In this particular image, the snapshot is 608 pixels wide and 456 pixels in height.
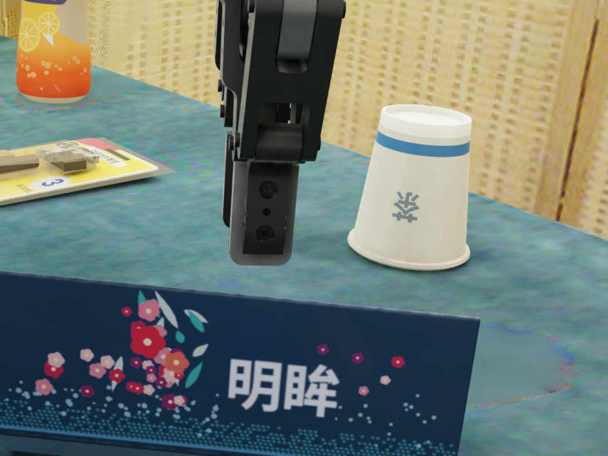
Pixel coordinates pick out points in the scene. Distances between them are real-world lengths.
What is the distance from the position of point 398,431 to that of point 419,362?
0.081ft

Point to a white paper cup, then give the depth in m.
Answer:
[389,228], 0.513 m

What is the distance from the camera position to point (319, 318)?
0.270 meters

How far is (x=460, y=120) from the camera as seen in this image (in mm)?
530

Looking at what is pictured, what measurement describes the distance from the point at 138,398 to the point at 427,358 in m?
0.091

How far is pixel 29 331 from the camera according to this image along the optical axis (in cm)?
27.5

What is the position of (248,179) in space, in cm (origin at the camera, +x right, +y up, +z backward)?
(-1.8, 1.6, -29.9)

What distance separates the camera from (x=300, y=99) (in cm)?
26.5

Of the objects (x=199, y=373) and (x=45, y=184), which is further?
(x=45, y=184)

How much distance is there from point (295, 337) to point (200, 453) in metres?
0.052

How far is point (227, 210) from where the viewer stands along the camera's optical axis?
0.347 meters

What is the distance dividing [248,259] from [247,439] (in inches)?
2.55

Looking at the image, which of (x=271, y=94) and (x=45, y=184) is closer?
(x=271, y=94)

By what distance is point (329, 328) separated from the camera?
271 millimetres

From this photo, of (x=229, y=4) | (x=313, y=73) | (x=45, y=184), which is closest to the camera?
(x=313, y=73)

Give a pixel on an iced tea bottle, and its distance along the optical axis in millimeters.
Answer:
(45, 80), 804 millimeters

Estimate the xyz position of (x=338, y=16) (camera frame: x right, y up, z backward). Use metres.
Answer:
(0.010, 0.058, -0.247)

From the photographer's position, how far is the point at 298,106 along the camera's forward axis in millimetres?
295

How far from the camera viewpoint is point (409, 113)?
1.767 feet
